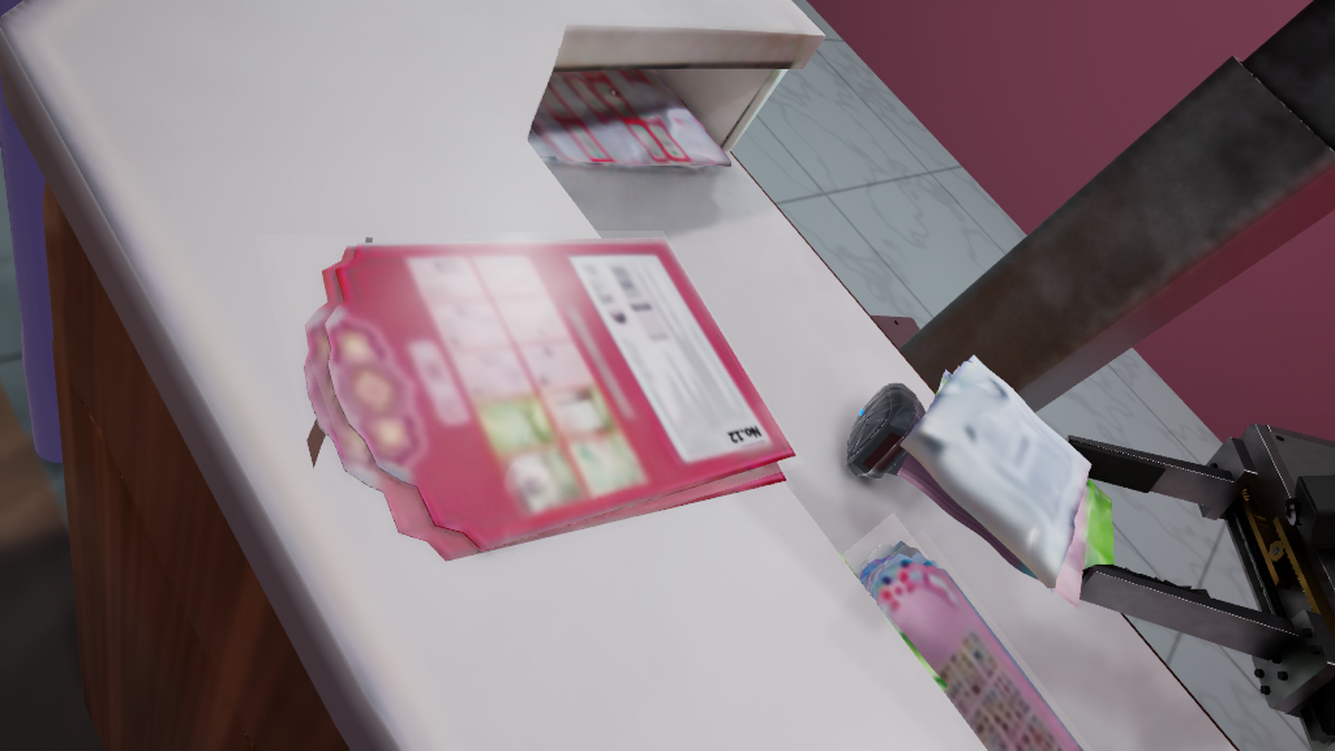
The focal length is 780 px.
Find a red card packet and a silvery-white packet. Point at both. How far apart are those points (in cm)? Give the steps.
Red card packet: pixel (445, 383), depth ≈ 29.1 cm
Silvery-white packet: pixel (982, 425), depth ≈ 35.4 cm
Difference in the image plane ≈ 22.6 cm
Depth difference = 35.4 - 29.1 = 6.3 cm
Straight-line distance = sqrt(difference in the image plane^2 + depth difference^2) = sqrt(22.6^2 + 6.3^2) = 23.5 cm
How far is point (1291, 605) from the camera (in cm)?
35.4
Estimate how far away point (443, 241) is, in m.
0.333
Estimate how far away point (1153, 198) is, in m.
0.832
